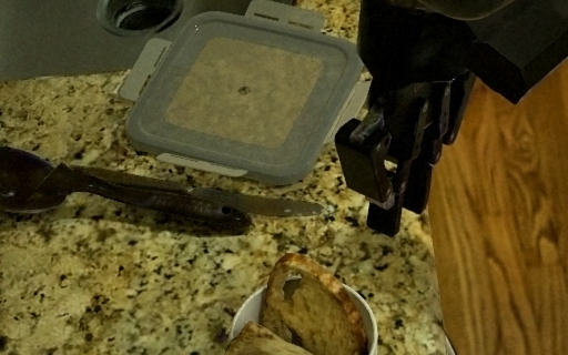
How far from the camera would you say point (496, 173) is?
In camera coordinates, point (496, 173) has a depth of 93.7 in.

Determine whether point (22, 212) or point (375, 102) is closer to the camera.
Of point (22, 212) and point (375, 102), the shallower in depth is point (375, 102).

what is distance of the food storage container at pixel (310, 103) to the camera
The food storage container at pixel (310, 103) lies at roughly 48.9 in from the camera.

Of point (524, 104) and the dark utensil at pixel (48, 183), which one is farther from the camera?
Of the dark utensil at pixel (48, 183) and point (524, 104), the one with the larger depth is point (524, 104).

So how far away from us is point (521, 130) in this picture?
Point (521, 130) sits 96.0 in from the camera.

